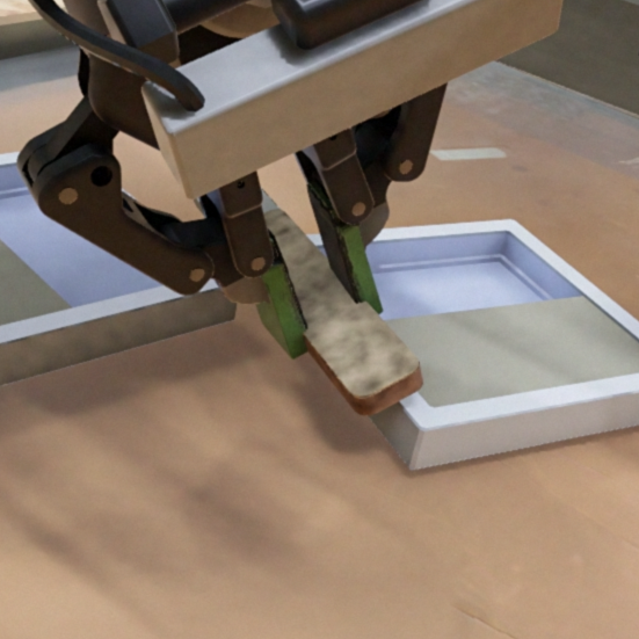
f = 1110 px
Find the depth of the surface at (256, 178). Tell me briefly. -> Roughly 311 mm.
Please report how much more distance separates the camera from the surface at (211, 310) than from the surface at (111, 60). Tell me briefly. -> 195 mm.
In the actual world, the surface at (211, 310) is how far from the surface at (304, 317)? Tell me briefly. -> roughly 41 mm
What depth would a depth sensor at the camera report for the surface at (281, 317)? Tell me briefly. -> Close to 349 mm.
